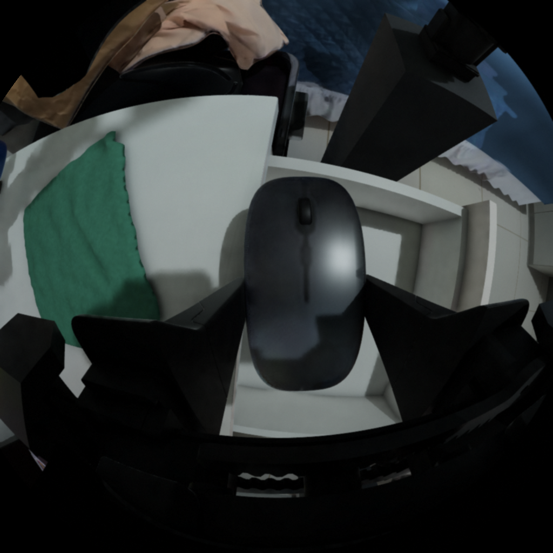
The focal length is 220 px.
Prompt: I'd like the distance from the camera to the grey computer mouse seen at column 284, row 277. Reply in plain English.
Response: The grey computer mouse seen at column 284, row 277 sits 3.8 inches from the camera.

Prompt: Check whether the distance from the camera to the point at column 407, row 219 exceeds 20 inches. Answer yes or no.
Response: No.

Prompt: Camera distance of the point at column 92, row 277? Reply in plain English.
Response: In camera coordinates, the point at column 92, row 277 has a depth of 5.5 inches.

Prompt: Depth of the point at column 322, row 256 from the viewer? Reply in plain English.
Response: The picture puts the point at column 322, row 256 at a depth of 3.8 inches.

